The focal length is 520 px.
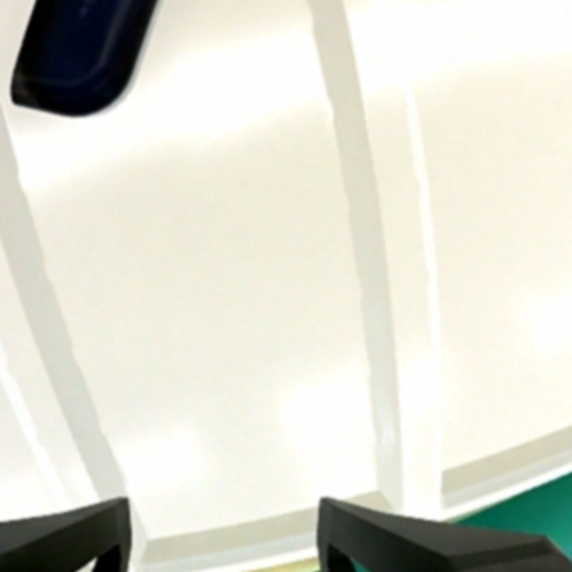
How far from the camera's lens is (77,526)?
8.0 centimetres

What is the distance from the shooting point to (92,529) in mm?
88

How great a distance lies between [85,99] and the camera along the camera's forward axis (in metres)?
0.119

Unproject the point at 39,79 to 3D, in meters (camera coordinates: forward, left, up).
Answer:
(0.113, 0.061, 0.054)

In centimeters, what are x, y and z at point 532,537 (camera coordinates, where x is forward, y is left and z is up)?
(6.2, -3.6, -3.4)

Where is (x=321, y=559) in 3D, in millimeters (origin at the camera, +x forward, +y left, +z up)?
(120, -10, -70)

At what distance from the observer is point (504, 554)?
57mm

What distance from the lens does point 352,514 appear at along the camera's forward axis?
3.81 inches

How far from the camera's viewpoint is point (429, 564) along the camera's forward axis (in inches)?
2.41

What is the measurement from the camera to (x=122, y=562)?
10.8 centimetres

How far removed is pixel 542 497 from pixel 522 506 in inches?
0.58

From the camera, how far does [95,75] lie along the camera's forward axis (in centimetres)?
11.6

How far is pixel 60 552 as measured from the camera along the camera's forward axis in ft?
0.233
